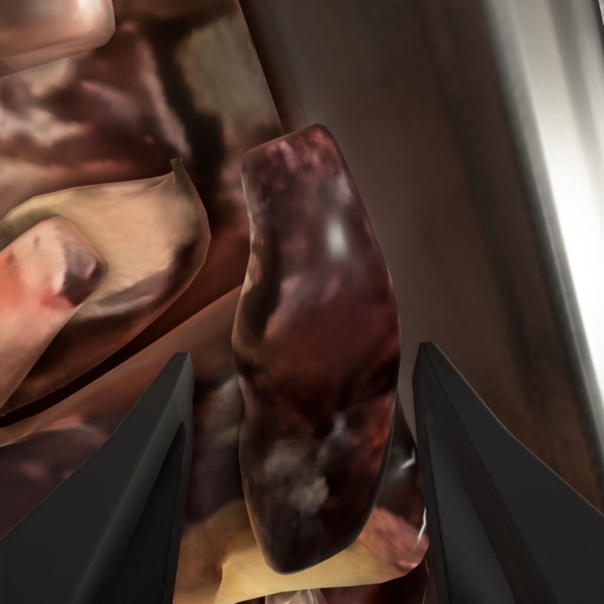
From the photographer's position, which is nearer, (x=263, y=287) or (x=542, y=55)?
(x=542, y=55)

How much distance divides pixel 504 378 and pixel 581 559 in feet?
0.186

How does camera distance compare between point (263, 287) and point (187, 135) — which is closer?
point (263, 287)

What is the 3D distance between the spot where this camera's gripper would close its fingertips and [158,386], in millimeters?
34

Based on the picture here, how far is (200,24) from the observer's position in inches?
7.08

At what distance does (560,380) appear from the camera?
0.104 m

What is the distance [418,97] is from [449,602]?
0.319 feet

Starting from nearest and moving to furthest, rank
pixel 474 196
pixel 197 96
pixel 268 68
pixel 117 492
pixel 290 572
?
pixel 117 492, pixel 474 196, pixel 290 572, pixel 197 96, pixel 268 68

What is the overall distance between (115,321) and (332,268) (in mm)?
75

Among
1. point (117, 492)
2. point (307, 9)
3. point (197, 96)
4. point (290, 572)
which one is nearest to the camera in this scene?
point (117, 492)

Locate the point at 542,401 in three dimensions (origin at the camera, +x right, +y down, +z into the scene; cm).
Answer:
(4.8, 2.0, 11.4)

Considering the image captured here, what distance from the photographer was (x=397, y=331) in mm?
118

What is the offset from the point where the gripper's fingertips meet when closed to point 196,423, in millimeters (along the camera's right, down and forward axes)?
(-25, 14, 1)

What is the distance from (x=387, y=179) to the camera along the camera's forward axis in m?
0.149

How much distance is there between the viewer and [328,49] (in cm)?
15.7

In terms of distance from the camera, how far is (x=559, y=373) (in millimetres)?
103

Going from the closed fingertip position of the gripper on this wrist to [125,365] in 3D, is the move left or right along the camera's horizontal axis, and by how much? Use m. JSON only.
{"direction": "left", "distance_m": 0.051}

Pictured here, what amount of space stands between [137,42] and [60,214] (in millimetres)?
65

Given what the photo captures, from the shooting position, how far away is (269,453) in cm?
12.1

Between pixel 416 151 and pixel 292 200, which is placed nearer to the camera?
pixel 292 200

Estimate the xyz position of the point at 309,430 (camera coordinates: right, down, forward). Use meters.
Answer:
(0.002, 0.027, 0.118)

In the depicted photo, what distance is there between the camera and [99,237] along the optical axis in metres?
0.148

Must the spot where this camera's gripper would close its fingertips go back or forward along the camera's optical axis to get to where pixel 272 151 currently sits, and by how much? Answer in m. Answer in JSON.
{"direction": "back", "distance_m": 0.027}

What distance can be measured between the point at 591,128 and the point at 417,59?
0.115 feet

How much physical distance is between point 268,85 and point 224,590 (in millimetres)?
177

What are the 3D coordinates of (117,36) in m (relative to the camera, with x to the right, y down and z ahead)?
(-0.057, -0.081, 0.175)

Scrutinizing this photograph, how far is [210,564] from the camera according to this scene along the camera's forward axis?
0.149 m
